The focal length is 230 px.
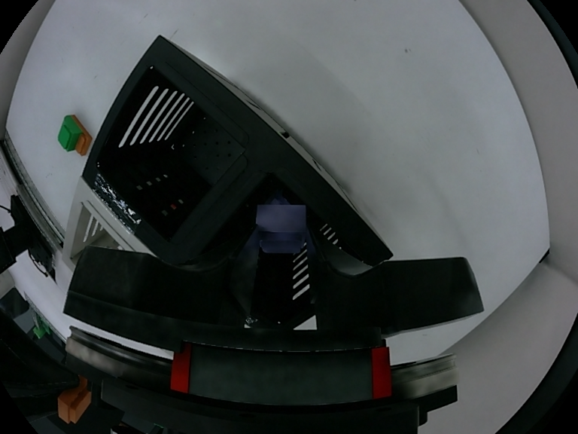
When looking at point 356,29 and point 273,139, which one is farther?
point 356,29

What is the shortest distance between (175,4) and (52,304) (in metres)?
0.786

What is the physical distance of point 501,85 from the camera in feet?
0.593

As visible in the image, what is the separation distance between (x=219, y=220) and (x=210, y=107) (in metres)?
0.059

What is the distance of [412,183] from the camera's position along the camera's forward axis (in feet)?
0.791

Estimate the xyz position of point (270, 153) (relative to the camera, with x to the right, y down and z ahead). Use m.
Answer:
(-0.009, -0.031, 0.108)

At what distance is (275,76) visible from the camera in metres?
0.204

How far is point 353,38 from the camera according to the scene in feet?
0.605

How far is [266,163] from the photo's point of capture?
0.359 ft

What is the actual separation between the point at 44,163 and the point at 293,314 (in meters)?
0.486

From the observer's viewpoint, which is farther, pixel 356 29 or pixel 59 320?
pixel 59 320

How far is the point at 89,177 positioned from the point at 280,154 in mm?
132

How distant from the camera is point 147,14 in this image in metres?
0.165

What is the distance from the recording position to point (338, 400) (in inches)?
0.91

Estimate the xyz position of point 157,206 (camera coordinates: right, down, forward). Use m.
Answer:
(-0.104, -0.009, 0.161)

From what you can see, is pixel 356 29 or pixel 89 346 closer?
pixel 89 346

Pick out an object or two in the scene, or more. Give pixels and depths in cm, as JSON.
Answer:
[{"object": "orange toy brick", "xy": [85, 144], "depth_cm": 21.7}]

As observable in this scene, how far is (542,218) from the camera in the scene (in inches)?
9.79
